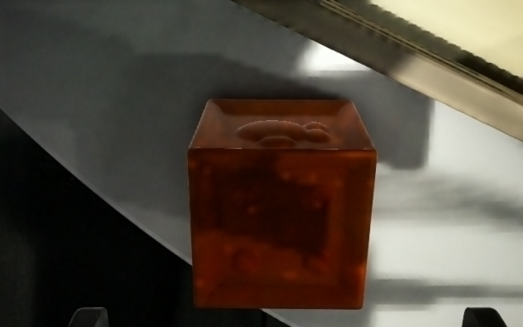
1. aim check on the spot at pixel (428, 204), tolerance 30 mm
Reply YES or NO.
NO.
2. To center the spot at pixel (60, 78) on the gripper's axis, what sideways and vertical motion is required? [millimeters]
The in-plane displacement from the gripper axis to the spot at pixel (60, 78) amounts to 79 mm left and 44 mm up.
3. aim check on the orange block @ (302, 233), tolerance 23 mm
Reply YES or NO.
YES.
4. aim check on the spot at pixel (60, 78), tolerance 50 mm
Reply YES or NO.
NO.
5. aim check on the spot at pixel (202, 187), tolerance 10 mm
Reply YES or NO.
NO.
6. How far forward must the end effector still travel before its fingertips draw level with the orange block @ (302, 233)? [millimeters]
Depth-wise, along the approach, the orange block @ (302, 233) lies in front of the fingers by 25 mm.
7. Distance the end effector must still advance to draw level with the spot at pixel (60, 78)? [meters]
Ignoring sideways offset, the spot at pixel (60, 78) is ahead of the fingertips along the approach axis by 0.076 m.
